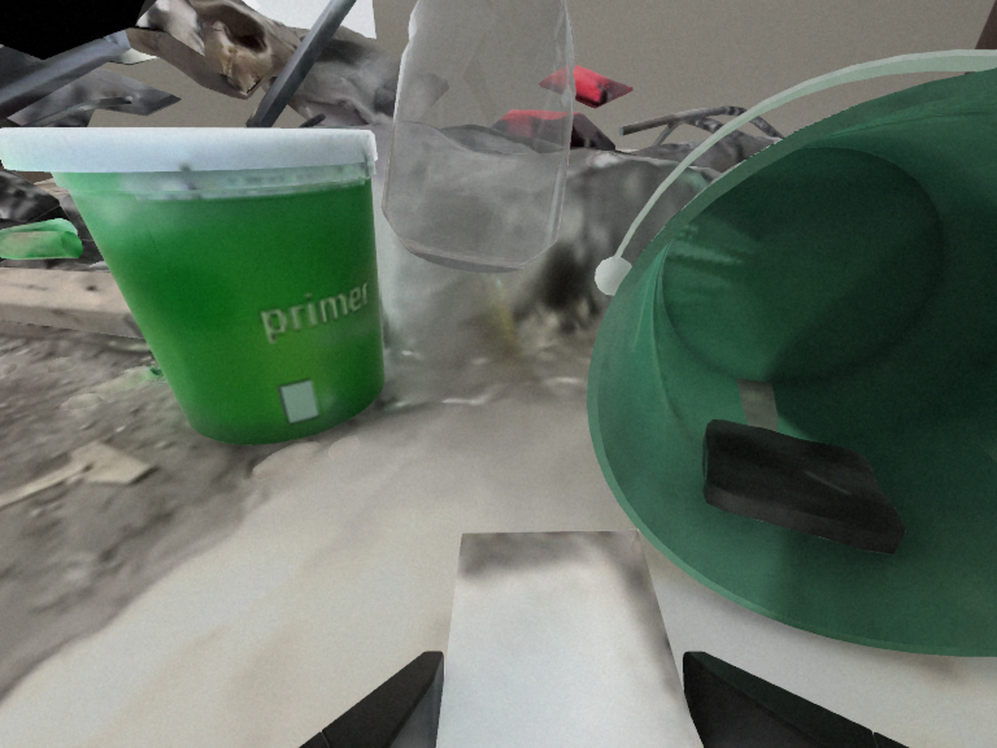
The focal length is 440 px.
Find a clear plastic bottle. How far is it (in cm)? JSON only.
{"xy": [462, 195], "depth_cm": 26.4}
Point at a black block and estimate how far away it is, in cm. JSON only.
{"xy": [791, 486], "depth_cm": 19.3}
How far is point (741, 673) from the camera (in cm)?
7.9
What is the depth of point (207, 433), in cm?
33.2
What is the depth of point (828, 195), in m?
0.266
